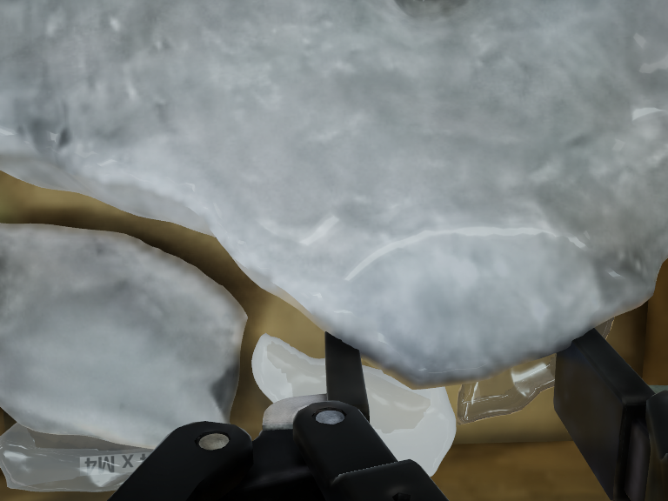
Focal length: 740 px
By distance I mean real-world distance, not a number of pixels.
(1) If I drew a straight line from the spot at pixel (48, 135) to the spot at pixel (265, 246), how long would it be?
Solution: 2.2in
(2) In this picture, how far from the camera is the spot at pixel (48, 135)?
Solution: 6.3in
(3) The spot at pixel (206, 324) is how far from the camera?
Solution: 9.3in
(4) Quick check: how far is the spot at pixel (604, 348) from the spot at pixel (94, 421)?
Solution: 6.3in
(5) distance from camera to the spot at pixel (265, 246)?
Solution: 5.9in
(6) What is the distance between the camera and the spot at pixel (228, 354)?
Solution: 9.5in
